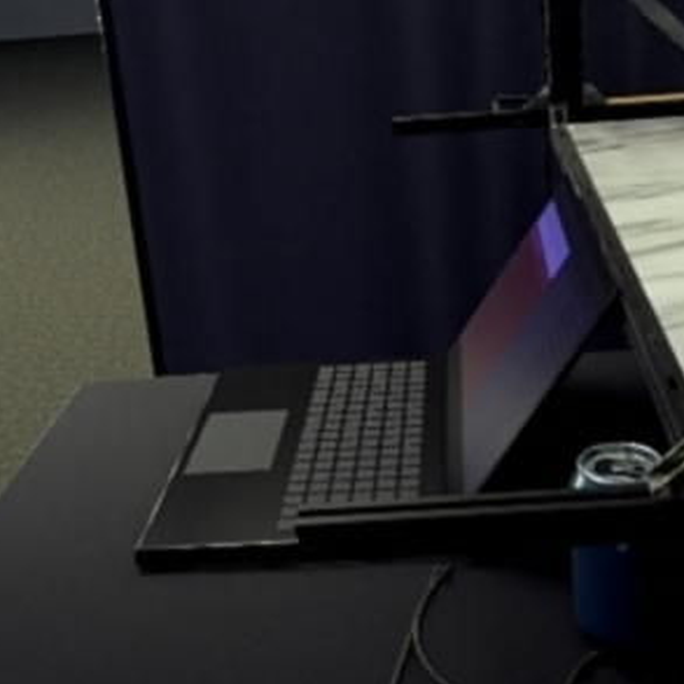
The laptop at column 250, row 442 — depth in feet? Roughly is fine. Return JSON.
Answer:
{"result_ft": 4}
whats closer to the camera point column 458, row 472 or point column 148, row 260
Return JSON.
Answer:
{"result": "point column 458, row 472"}
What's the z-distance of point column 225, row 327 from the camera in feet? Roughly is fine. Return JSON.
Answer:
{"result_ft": 7}
